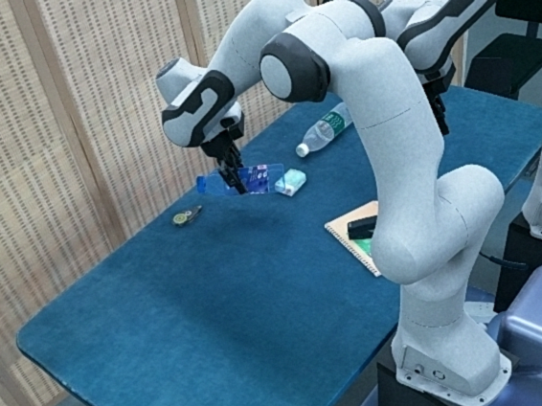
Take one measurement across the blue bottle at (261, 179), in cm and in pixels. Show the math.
True size ≈ 6.5 cm
Opposite edges: (260, 165), (263, 193)
Size in pixels = √((263 − 260)² + (193 − 165)²) = 28 px
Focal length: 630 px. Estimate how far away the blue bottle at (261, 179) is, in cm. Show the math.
Distance from the camera = focal length × true size / size in pixels = 630 × 6.5 / 28 = 146.2 cm
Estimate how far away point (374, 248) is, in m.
0.956
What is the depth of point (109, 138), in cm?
179.3
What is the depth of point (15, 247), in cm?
173.7
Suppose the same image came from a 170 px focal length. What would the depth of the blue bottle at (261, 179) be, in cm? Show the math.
Distance from the camera = focal length × true size / size in pixels = 170 × 6.5 / 28 = 39.5 cm
